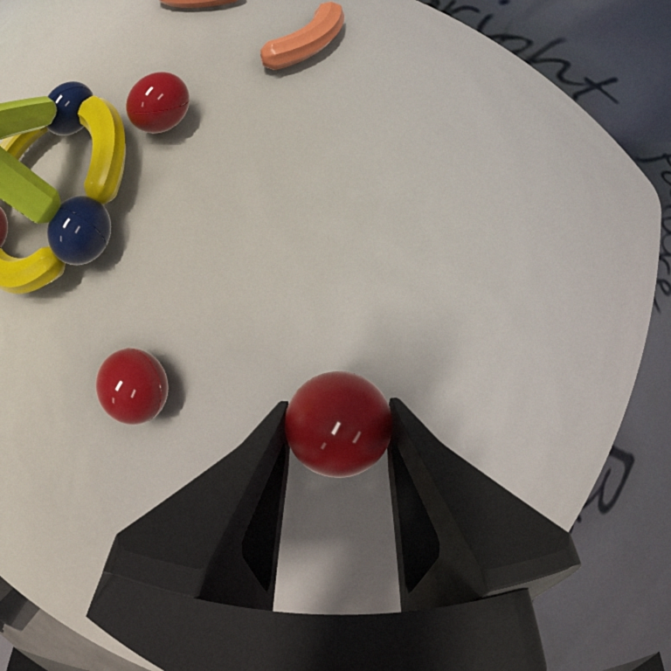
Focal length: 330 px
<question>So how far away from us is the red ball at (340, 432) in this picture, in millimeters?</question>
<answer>88 millimeters</answer>
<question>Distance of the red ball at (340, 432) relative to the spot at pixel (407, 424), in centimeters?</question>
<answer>1.9 centimeters</answer>
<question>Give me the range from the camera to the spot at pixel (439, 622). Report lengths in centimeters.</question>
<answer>3.2 centimeters</answer>
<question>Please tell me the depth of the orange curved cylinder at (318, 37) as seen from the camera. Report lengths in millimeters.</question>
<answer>137 millimeters</answer>
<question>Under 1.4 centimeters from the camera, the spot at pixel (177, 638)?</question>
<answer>no</answer>
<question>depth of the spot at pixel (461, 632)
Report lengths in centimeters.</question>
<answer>3.0 centimeters</answer>
